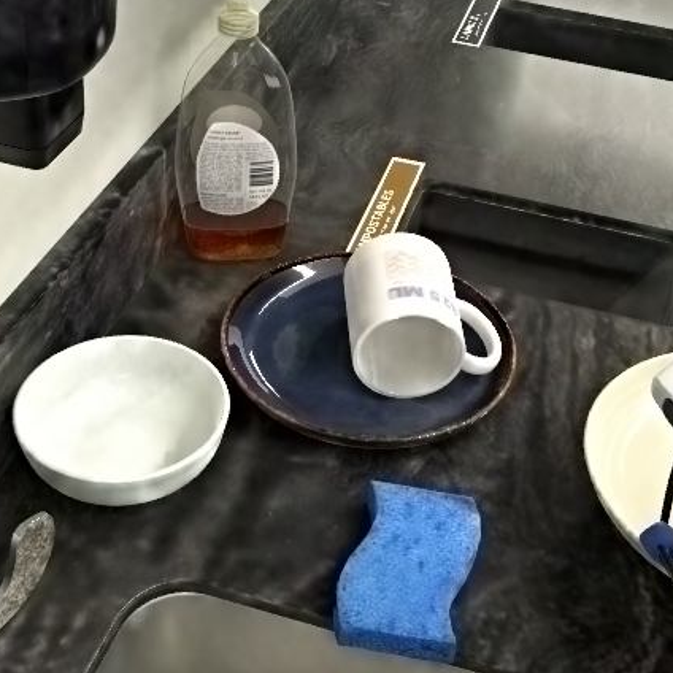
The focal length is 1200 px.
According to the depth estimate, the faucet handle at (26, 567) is 63.8 centimeters from the camera.
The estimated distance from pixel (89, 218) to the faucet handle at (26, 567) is 30.3 centimeters.
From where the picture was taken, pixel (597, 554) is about 77.6 centimeters away.
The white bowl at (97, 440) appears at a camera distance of 81.8 centimeters.
